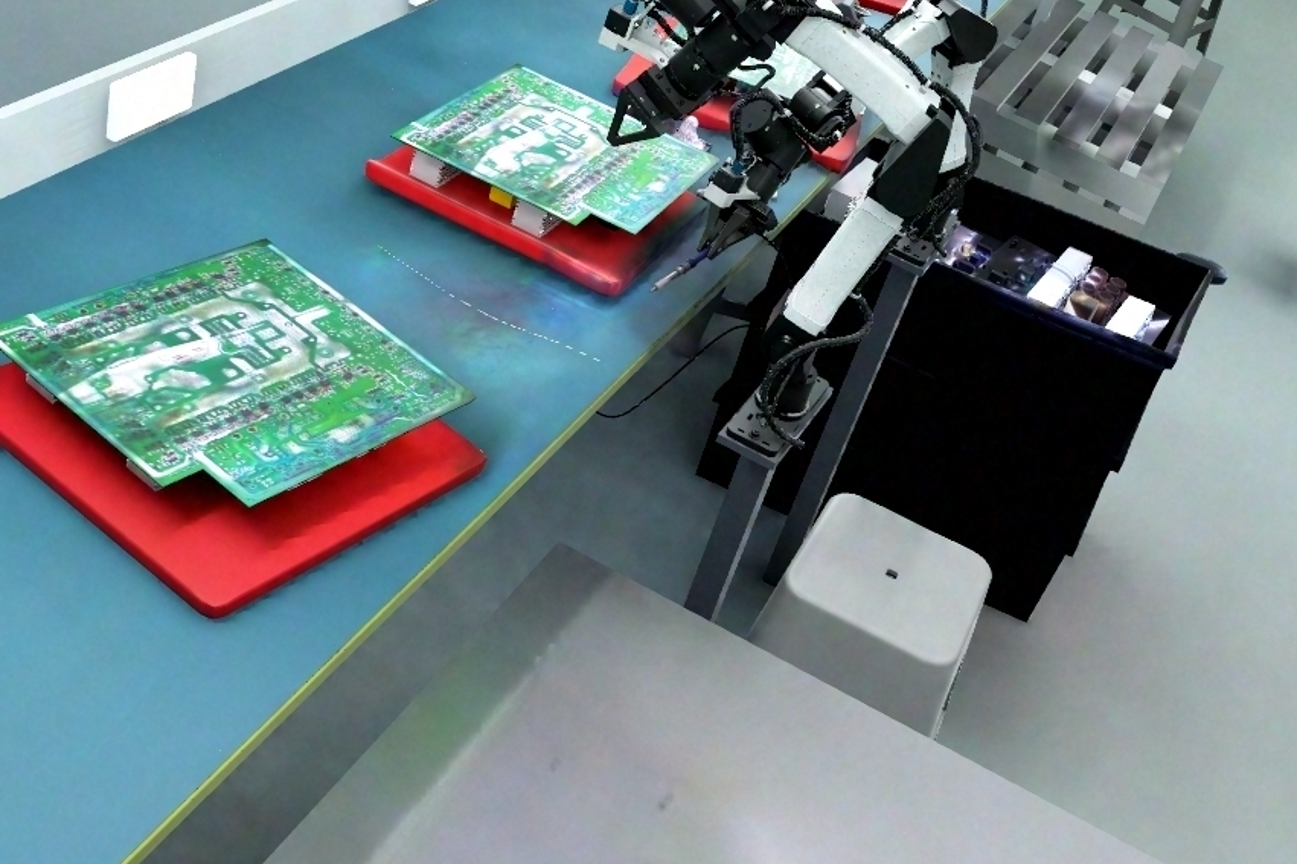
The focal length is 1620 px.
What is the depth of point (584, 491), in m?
3.037
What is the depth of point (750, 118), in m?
2.158
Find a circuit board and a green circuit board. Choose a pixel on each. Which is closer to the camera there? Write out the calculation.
Circuit board: at (270, 351), depth ≈ 171.5 cm
Green circuit board: at (526, 133), depth ≈ 226.3 cm
Depths: 171.5 < 226.3
Closer: circuit board
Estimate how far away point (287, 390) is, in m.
1.673
